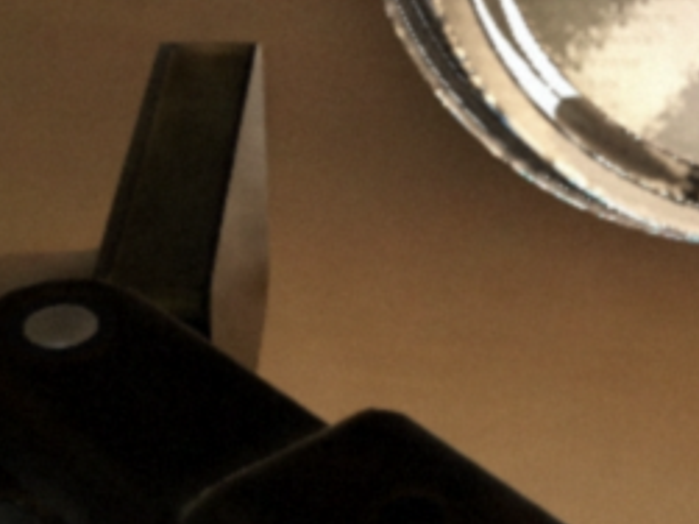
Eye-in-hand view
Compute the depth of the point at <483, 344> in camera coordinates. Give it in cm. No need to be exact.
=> Its depth is about 31 centimetres.
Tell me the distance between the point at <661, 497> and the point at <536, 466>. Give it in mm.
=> Looks like 20 millimetres.
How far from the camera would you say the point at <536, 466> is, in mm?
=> Depth: 321 millimetres.
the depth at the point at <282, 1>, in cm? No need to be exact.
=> I'd say 28 centimetres.
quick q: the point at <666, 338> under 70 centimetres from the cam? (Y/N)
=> Y
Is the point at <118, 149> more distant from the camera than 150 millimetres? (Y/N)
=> Y
